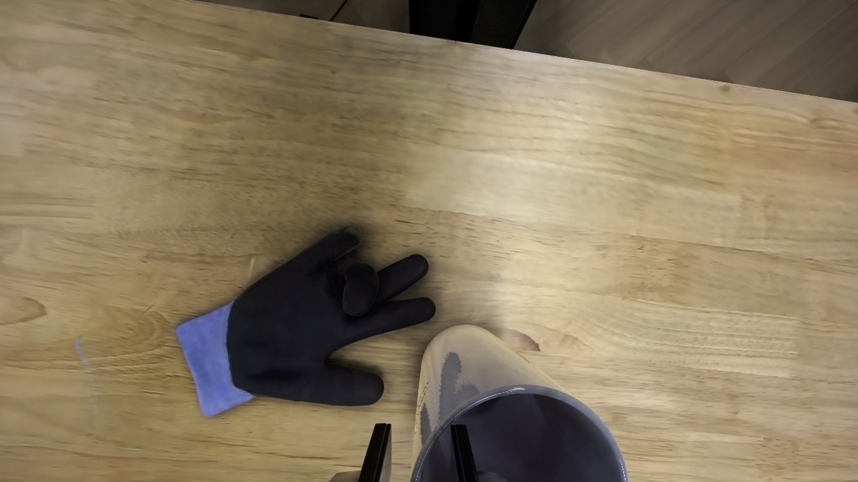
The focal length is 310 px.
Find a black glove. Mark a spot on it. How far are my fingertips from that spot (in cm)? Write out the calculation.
Where the fingertips would meet: pixel (421, 444), depth ≈ 13.6 cm
Black glove: pixel (291, 310), depth ≈ 22.3 cm
Ahead = object depth - fingertip depth = 22.3 - 13.6 = 8.7 cm
Right of the fingertips ≈ -9.6 cm
Down from the fingertips ≈ -4.0 cm
Total distance = sqrt(ahead^2 + right^2 + down^2) = sqrt(8.7^2 + (-9.6)^2 + (-4.0)^2) = 13.6 cm
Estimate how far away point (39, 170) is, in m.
0.229
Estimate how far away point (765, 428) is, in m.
0.254
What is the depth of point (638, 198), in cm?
25.3
